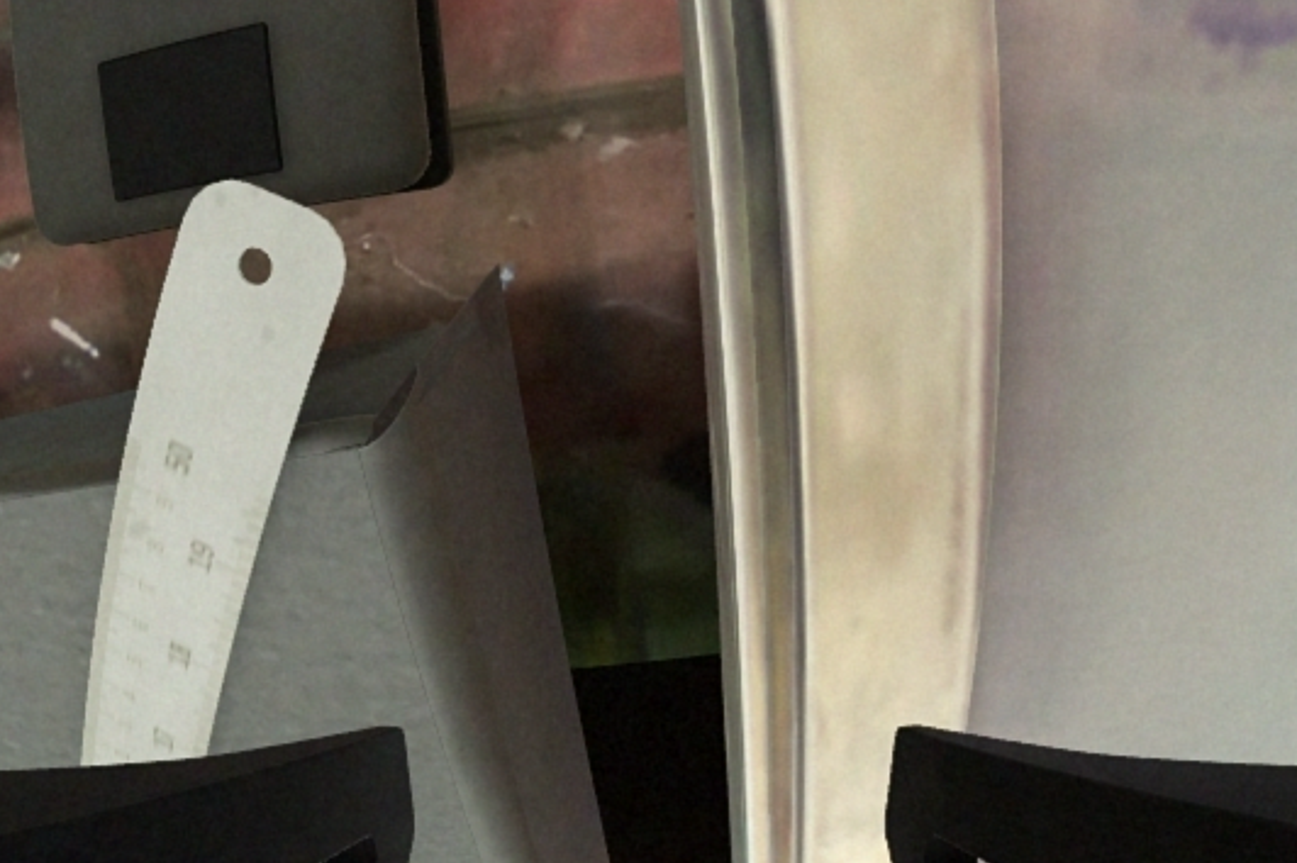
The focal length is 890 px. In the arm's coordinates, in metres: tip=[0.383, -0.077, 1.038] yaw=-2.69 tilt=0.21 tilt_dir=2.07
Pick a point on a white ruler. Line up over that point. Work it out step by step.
White ruler: at (215, 388)
Going straight down, the gripper lands at: (633, 172)
Error right in the picture ~ -0.072 m
Error up in the picture ~ 0.028 m, ignoring height (the point only appears below the landing spot because of the viewpoint)
Picture right, in the arm's axes = (cos(yaw), sin(yaw)) = (cos(-2.69), sin(-2.69)) = (-0.900, -0.436)
Picture up, in the arm's axes = (-sin(yaw), cos(yaw)) = (0.436, -0.900)
Move = error right * picture right + error up * picture up = -0.072 * (-0.900, -0.436) + 0.028 * (0.436, -0.900) = (0.077, 0.006) m
Target = tip + move = (0.383, -0.077) + (0.077, 0.006) = (0.460, -0.071) m
Length of the move = sqrt(0.077**2 + 0.006**2) = 0.077 m
Already lined up (within 0.02 m)? 0.077 >= 0.02, so no
